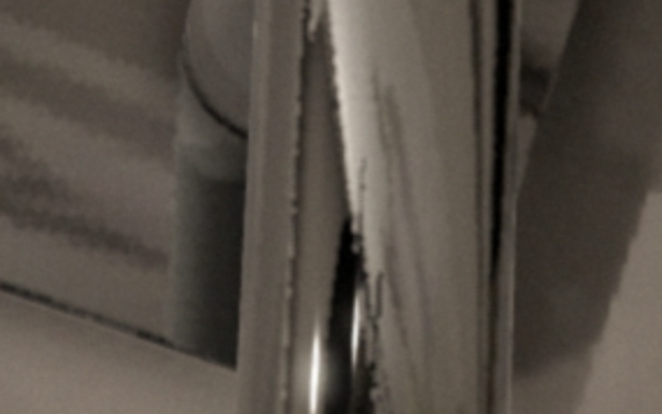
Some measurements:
* **closer one (point (268, 298), point (653, 143)):** Point (268, 298)
* **point (500, 396)-point (200, 380) closer to camera:** Point (500, 396)
* **estimated 3D distance, point (200, 380) to point (75, 368):** 14 millimetres
